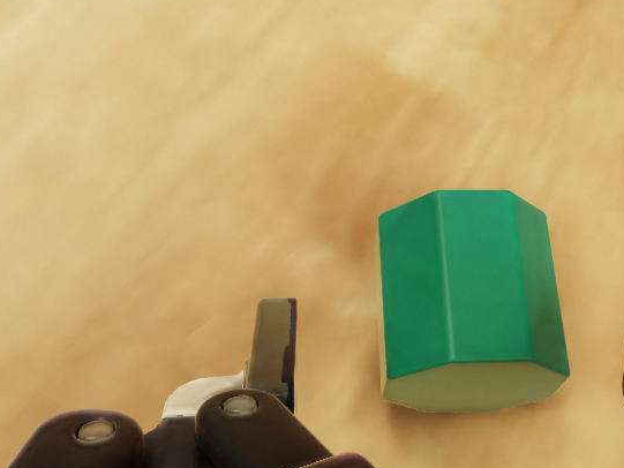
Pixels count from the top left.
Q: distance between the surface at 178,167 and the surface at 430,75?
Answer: About 7.4 cm.
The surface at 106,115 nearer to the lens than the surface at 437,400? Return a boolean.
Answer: False
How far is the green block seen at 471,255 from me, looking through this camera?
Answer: About 17.4 cm.
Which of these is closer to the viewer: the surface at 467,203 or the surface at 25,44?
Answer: The surface at 467,203.
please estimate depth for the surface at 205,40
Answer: About 24.5 cm.
